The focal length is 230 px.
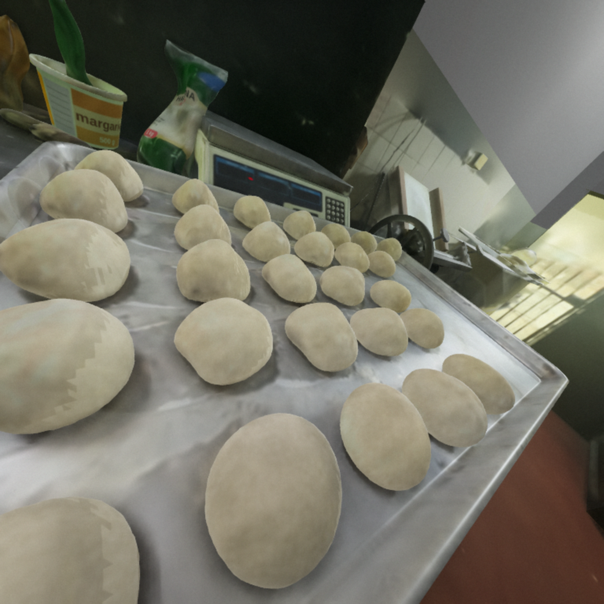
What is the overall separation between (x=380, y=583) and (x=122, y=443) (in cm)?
13.2

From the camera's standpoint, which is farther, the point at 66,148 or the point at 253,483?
the point at 66,148

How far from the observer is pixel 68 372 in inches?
3.53

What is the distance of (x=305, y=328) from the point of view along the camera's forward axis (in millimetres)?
192

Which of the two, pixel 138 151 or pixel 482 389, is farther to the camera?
pixel 138 151

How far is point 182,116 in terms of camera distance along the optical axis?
1.376ft

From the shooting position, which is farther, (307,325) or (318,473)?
(307,325)

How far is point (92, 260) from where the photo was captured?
0.483 ft

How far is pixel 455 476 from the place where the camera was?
164 mm

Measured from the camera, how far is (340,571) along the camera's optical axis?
0.349ft

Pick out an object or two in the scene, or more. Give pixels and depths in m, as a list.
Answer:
- tray dough ball [279,494]: 0.088 m
- green plastic spoon [65,37]: 0.300 m

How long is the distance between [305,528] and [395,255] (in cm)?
56.6

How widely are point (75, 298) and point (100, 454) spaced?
0.101m

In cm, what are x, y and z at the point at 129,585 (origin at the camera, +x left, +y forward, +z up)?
(5.2, 6.8, -8.6)

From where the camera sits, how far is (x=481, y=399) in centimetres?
22.9

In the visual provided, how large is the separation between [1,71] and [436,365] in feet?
2.556

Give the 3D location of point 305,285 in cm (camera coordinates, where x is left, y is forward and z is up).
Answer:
(-0.4, 24.9, 1.8)

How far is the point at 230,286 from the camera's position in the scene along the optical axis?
0.201 meters
